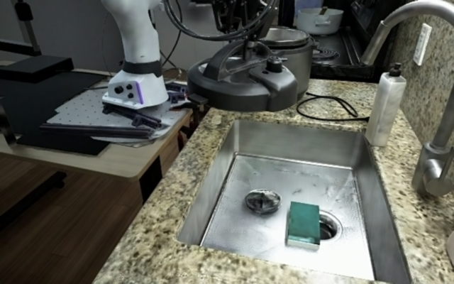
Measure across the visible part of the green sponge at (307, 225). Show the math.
Actual size ~ 7.3 cm
Edge pixels: (288, 224), (319, 227)
Size in pixels = sqrt((319 - 288)**2 + (227 - 224)**2) = 31 px
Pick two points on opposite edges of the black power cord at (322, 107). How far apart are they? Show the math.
Actual size ~ 18.3 cm
Edge pixels: (298, 103), (357, 113)
Size in pixels = sqrt((357 - 298)**2 + (113 - 103)**2) = 60 px
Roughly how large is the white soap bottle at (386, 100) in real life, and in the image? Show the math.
Actual size ~ 18.3 cm
Edge pixels: (372, 145), (394, 76)
Size in pixels = sqrt((394 - 372)**2 + (145 - 76)**2) = 72 px
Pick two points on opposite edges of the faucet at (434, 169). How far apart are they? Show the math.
Actual size ~ 9.8 cm
Edge pixels: (430, 194), (439, 146)
Size in pixels = sqrt((439 - 430)**2 + (194 - 146)**2) = 49 px
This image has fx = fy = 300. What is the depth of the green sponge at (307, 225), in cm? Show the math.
Depth = focal length * actual size / size in pixels = 300 * 7.3 / 31 = 70.6 cm
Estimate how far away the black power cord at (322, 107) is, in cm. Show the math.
Depth = focal length * actual size / size in pixels = 300 * 18.3 / 60 = 91.5 cm
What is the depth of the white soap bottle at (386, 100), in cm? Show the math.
Depth = focal length * actual size / size in pixels = 300 * 18.3 / 72 = 76.2 cm
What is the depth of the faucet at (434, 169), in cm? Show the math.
Depth = focal length * actual size / size in pixels = 300 * 9.8 / 49 = 60.0 cm
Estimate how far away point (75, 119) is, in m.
1.027
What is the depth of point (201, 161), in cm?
73.9
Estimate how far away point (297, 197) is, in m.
0.860
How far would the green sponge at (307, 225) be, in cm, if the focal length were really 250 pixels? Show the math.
Depth = focal length * actual size / size in pixels = 250 * 7.3 / 31 = 58.9 cm
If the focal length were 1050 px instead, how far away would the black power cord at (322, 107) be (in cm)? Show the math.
Depth = focal length * actual size / size in pixels = 1050 * 18.3 / 60 = 320.2 cm
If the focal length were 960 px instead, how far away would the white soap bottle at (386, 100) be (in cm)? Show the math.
Depth = focal length * actual size / size in pixels = 960 * 18.3 / 72 = 244.0 cm
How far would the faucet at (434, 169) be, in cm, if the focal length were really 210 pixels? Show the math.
Depth = focal length * actual size / size in pixels = 210 * 9.8 / 49 = 42.0 cm
